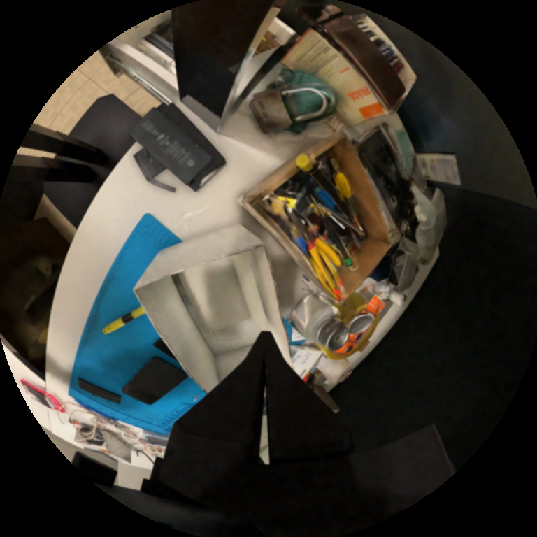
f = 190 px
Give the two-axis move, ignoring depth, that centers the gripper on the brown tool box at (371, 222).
Translate 140 mm to the right and 45 mm up.

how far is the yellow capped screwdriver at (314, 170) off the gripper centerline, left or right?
Should be 39 mm to the right.

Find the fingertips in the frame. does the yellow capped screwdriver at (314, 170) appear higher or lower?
The yellow capped screwdriver at (314, 170) is higher in the frame.

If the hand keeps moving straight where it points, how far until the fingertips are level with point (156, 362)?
Something like 63 mm.

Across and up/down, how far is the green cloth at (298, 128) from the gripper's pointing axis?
To center the green cloth at (298, 128) on the tool axis, the gripper moves 35 mm to the right and 157 mm up.

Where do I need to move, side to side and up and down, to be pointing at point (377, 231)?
Correction is 150 mm to the right and 33 mm up.

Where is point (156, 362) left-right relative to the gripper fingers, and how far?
That's 161 mm to the left.

